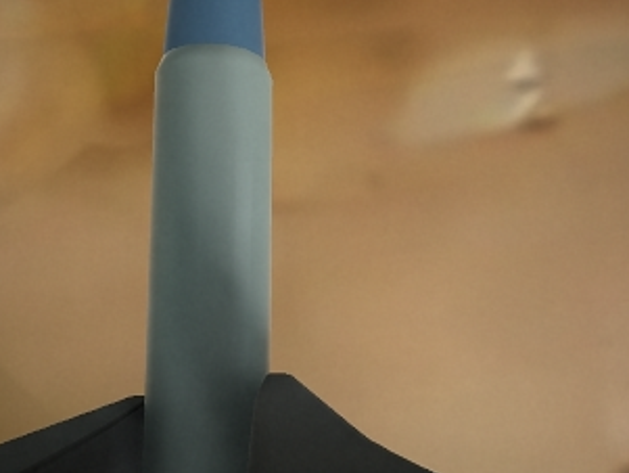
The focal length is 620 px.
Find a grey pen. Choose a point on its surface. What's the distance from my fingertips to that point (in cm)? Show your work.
Where the fingertips would meet: pixel (213, 439), depth: about 7.1 cm
Grey pen: pixel (214, 149), depth: about 6.4 cm
Forward = object depth - fingertip depth = 6.4 - 7.1 = -0.7 cm
Right of the fingertips: about 0.1 cm
Down from the fingertips: about -3.3 cm
Distance = sqrt(forward^2 + right^2 + down^2) = sqrt((-0.7)^2 + 0.1^2 + (-3.3)^2) = 3.4 cm
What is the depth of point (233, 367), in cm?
6.1
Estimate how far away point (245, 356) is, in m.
0.06
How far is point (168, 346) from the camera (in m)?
0.06
